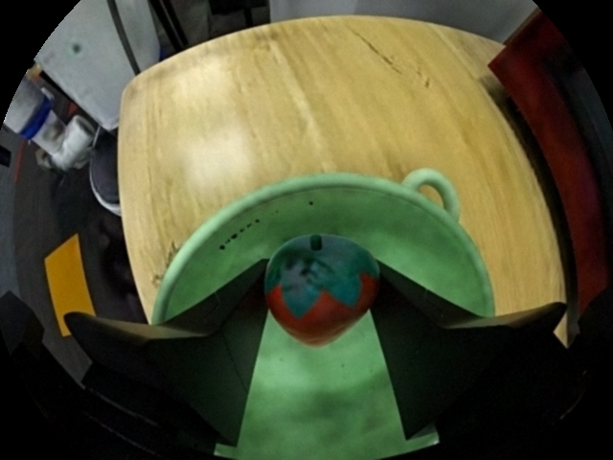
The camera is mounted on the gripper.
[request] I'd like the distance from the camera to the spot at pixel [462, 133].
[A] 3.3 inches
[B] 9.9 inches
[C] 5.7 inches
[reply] C
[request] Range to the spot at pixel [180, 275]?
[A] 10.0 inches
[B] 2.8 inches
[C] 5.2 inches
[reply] B
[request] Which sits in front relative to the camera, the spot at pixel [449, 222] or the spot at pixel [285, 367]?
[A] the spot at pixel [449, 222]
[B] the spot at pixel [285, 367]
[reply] A
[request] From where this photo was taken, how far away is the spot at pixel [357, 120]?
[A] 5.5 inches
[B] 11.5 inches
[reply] A
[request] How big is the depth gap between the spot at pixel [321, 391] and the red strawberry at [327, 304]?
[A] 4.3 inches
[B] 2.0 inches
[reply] B
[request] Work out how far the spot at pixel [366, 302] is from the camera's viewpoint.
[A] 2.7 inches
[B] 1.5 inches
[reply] A
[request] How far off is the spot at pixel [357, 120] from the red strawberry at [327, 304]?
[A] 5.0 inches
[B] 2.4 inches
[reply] A
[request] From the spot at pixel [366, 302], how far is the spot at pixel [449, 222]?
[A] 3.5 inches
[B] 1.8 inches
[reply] B
